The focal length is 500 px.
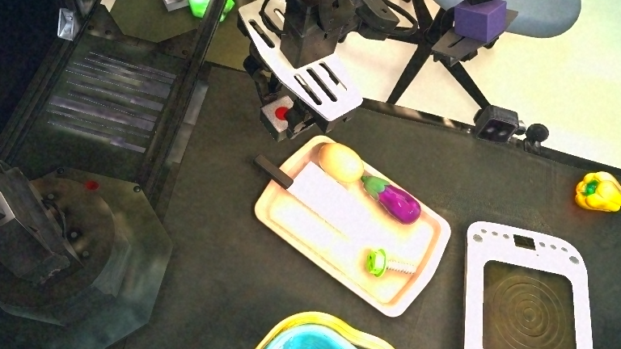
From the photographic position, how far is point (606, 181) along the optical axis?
656mm

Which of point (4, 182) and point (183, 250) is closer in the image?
point (4, 182)

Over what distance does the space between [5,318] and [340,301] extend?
1.144 feet

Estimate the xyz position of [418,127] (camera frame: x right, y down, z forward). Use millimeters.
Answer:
(153, -67, 707)

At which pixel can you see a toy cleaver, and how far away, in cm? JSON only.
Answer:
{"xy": [318, 185], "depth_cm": 63.0}

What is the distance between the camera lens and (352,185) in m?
0.650

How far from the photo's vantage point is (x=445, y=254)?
0.631 meters

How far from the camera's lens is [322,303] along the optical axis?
58.2cm

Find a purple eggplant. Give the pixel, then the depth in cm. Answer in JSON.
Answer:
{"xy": [399, 211], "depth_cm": 61.4}

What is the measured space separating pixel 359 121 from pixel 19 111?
0.430 meters

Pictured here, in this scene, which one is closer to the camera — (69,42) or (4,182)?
(4,182)

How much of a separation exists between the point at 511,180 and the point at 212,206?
0.408 m

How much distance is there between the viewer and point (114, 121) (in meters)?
0.641

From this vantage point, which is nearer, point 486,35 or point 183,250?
point 183,250

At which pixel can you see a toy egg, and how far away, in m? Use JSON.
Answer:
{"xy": [342, 170], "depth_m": 0.614}

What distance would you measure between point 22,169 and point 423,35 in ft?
4.335

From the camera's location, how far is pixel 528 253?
0.615 m

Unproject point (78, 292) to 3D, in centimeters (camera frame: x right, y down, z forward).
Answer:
(-20.6, 10.4, 44.4)

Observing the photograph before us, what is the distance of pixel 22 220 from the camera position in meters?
0.365

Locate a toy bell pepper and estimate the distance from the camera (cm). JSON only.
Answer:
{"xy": [600, 200], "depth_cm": 65.5}

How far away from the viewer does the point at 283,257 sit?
598mm
